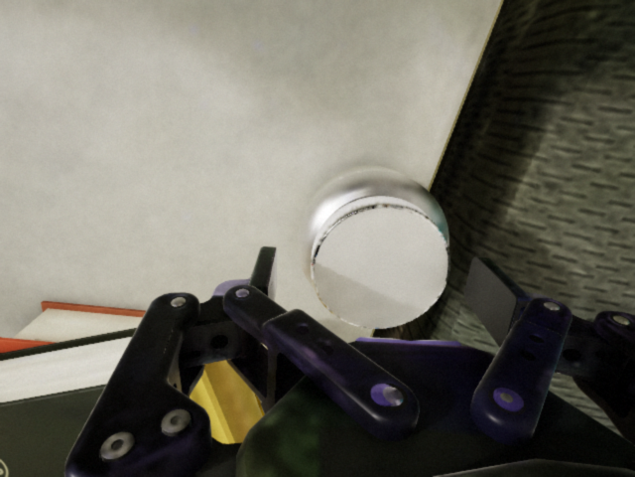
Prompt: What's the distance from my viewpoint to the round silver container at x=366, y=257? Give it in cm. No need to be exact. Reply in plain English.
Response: The range from the camera to the round silver container at x=366, y=257 is 16 centimetres.

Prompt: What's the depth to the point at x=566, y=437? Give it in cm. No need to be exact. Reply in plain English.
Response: Measured from the camera, the point at x=566, y=437 is 7 centimetres away.

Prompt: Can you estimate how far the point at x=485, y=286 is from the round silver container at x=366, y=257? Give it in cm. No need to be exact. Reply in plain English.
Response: From the round silver container at x=366, y=257 to the point at x=485, y=286 it is 5 centimetres.

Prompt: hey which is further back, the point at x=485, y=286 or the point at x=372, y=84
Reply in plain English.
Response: Ranking the point at x=485, y=286 and the point at x=372, y=84 by depth, the farther comes out as the point at x=372, y=84.

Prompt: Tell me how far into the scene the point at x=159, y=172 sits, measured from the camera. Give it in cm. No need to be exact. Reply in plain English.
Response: The distance from the camera to the point at x=159, y=172 is 21 centimetres.

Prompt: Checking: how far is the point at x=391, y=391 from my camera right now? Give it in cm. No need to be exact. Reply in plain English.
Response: The distance from the camera to the point at x=391, y=391 comes out to 7 centimetres.

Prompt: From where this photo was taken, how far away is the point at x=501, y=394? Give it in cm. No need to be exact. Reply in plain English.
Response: By my estimate, the point at x=501, y=394 is 7 centimetres from the camera.

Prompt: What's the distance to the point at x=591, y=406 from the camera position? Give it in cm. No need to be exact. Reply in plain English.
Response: Relative to the camera, the point at x=591, y=406 sits at a depth of 32 centimetres.

